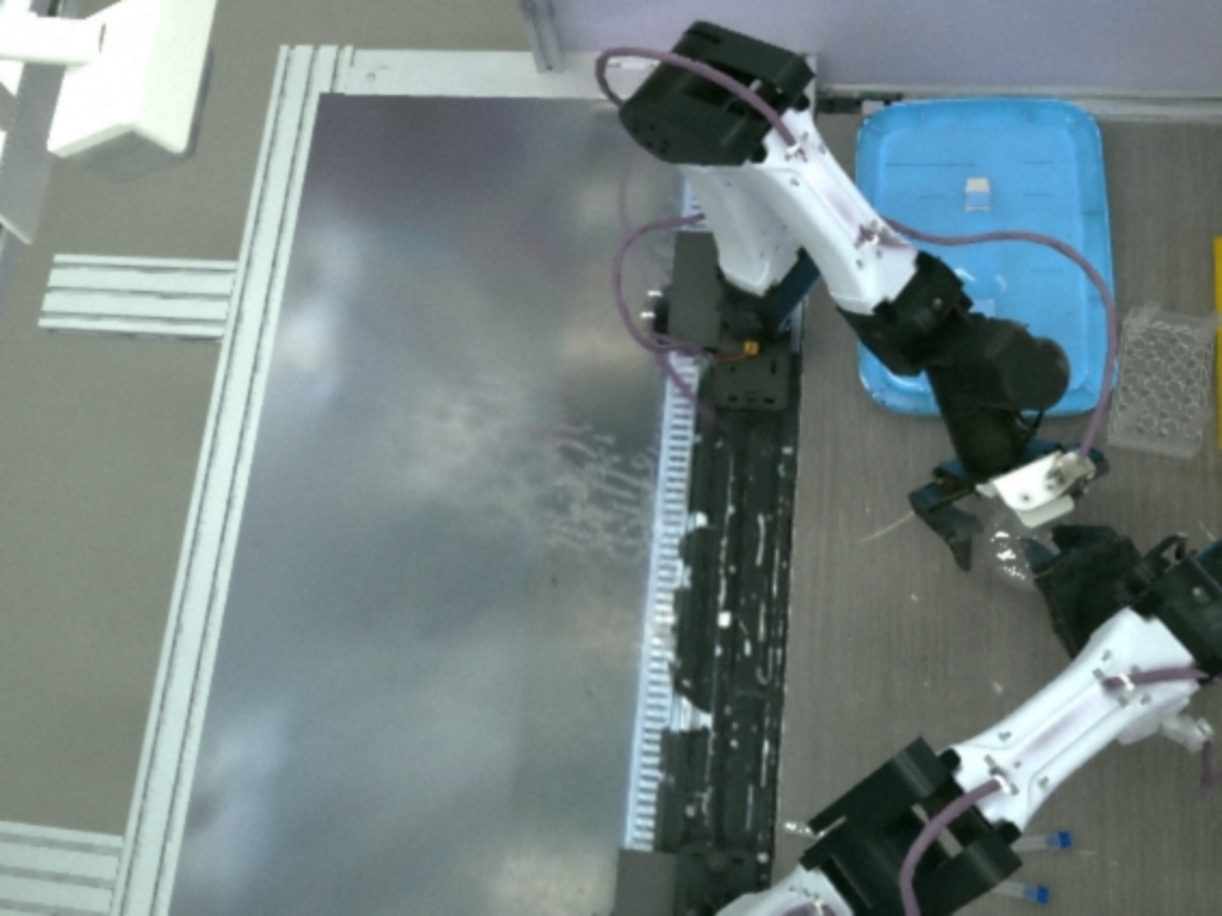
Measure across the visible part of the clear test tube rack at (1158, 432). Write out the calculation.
Real size: about 13.6 cm
Edge pixels: (1152, 452), (1172, 312)
Size in pixels = sqrt((1172 - 1152)^2 + (452 - 312)^2) = 141 px
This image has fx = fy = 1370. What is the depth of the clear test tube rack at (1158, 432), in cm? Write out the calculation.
Depth = focal length * real size / size in pixels = 1370 * 13.6 / 141 = 132.1 cm
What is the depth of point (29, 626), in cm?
222.9
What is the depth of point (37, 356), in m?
2.390
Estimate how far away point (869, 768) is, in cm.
123.5
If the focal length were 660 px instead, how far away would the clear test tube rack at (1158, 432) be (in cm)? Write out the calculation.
Depth = focal length * real size / size in pixels = 660 * 13.6 / 141 = 63.7 cm
